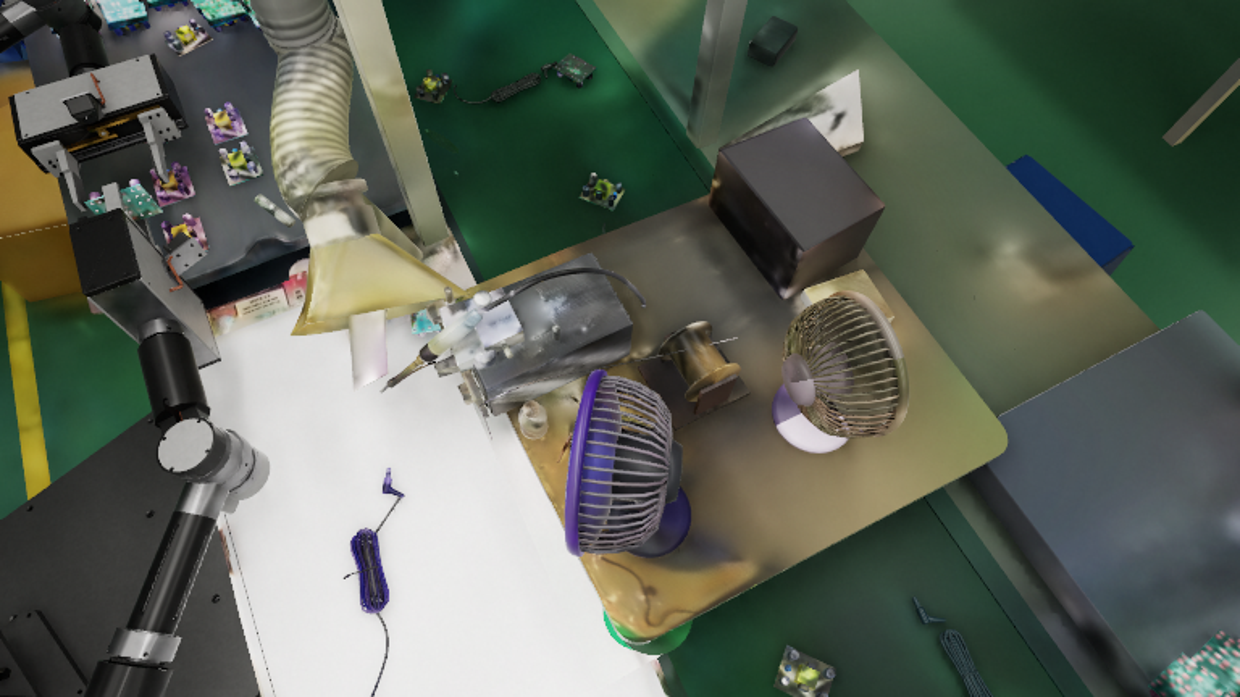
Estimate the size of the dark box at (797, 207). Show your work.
Real size ≈ 18.4 cm
Edge pixels: (746, 139), (843, 266)
Size in pixels = √((843 - 746)² + (266 - 139)²) = 160 px
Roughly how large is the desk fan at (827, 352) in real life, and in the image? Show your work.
Real size ≈ 13.1 cm
Edge pixels: (813, 304), (854, 438)
Size in pixels = √((854 - 813)² + (438 - 304)²) = 140 px
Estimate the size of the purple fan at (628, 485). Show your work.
Real size ≈ 13.2 cm
Edge pixels: (628, 379), (628, 551)
Size in pixels = 551 - 379 = 172 px
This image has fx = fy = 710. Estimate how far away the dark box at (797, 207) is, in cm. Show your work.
Depth = focal length × real size / size in pixels = 710 × 18.4 / 160 = 81.6 cm
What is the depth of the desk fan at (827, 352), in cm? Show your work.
Depth = focal length × real size / size in pixels = 710 × 13.1 / 140 = 66.4 cm
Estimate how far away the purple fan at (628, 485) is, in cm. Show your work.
Depth = focal length × real size / size in pixels = 710 × 13.2 / 172 = 54.5 cm
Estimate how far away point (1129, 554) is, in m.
0.737
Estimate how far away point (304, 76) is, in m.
0.683
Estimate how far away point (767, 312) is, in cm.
81.6
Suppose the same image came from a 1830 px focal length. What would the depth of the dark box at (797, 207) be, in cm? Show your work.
Depth = focal length × real size / size in pixels = 1830 × 18.4 / 160 = 210.4 cm
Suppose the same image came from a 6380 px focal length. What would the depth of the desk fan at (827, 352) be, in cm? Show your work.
Depth = focal length × real size / size in pixels = 6380 × 13.1 / 140 = 597.0 cm
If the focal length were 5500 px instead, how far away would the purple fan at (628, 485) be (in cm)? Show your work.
Depth = focal length × real size / size in pixels = 5500 × 13.2 / 172 = 422.1 cm
